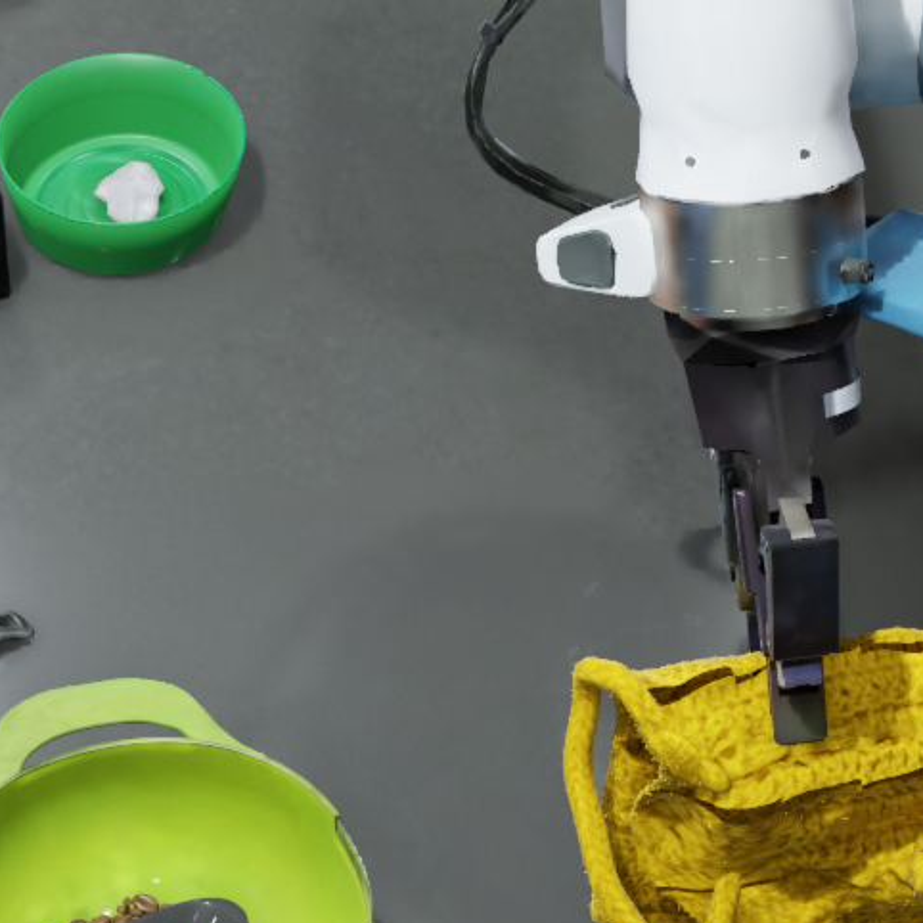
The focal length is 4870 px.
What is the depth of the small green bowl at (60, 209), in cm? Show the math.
Physical size ≈ 11.5 cm
Edges: (0, 164), (238, 164)
Size in the image = 238 - 0 = 238 px
Distance from the camera = focal length × physical size / size in the image = 4870 × 11.5 / 238 = 235.3 cm
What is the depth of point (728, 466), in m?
1.94
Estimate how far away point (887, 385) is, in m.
3.55
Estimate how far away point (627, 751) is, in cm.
196.7
